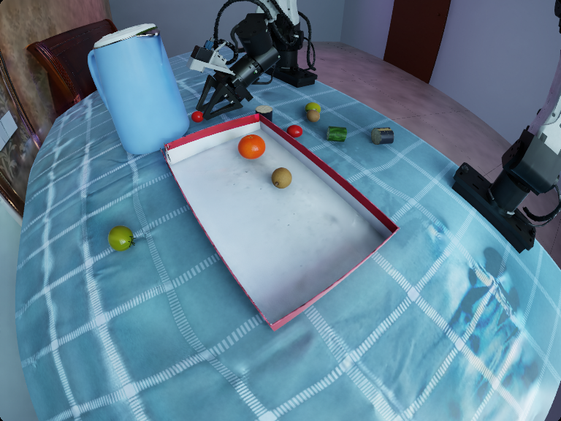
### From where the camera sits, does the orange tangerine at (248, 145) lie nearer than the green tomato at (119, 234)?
No.

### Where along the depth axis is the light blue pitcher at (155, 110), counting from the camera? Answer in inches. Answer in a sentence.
The light blue pitcher at (155, 110) sits about 13.6 in away.

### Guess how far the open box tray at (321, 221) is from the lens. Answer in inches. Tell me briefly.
Somewhere near 11.8 in.

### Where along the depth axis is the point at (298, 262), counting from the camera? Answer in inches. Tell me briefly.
10.4 in from the camera.

